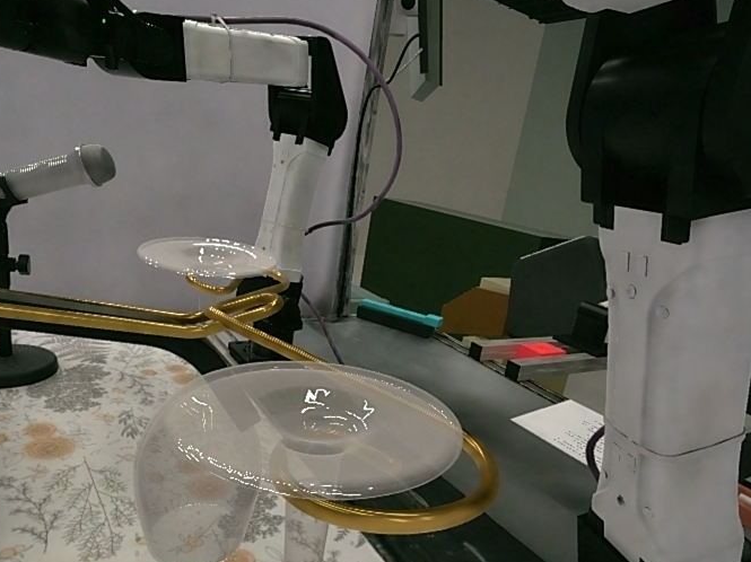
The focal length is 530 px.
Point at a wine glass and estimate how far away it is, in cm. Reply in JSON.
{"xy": [303, 414], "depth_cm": 12.6}
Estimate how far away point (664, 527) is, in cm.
26.3
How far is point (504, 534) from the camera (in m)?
0.527
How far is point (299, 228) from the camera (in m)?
0.743
